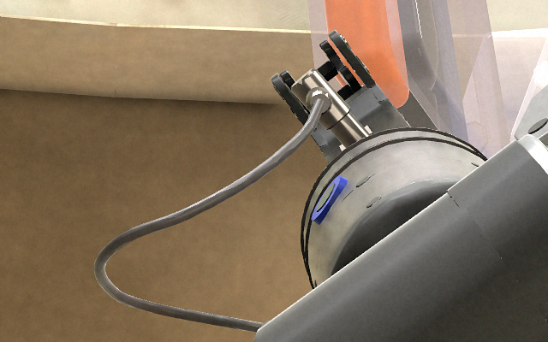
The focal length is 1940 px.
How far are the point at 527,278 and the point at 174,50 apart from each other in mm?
499

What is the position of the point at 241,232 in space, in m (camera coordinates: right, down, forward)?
(-0.014, 0.027, 0.862)

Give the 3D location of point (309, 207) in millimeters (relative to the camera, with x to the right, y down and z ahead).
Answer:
(9, 10, 510)

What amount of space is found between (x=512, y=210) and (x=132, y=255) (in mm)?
484

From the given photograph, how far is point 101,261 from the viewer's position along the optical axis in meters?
0.502

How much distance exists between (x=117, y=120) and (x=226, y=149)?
0.051 meters

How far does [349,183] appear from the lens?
18.81 inches

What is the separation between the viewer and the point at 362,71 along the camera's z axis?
1.902 ft

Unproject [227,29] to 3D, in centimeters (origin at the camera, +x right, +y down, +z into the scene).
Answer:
(-2.0, -6.2, 84.5)

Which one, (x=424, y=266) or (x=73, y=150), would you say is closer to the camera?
(x=424, y=266)

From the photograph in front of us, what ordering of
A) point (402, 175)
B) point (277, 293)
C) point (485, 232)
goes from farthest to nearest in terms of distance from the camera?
point (277, 293), point (402, 175), point (485, 232)

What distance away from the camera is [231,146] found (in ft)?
2.900

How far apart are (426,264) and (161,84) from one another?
510 mm

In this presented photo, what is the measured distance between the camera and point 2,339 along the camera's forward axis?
2.709 feet

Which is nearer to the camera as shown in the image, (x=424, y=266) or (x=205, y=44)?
(x=424, y=266)

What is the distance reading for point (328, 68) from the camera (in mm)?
603

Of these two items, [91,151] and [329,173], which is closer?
[329,173]

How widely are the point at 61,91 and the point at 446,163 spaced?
0.452 m

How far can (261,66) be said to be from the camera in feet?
2.854

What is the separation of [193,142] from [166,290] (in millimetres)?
77

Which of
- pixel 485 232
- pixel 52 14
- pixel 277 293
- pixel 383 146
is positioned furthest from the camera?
pixel 52 14

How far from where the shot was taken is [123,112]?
0.888 m

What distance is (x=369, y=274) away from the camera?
39.0 cm
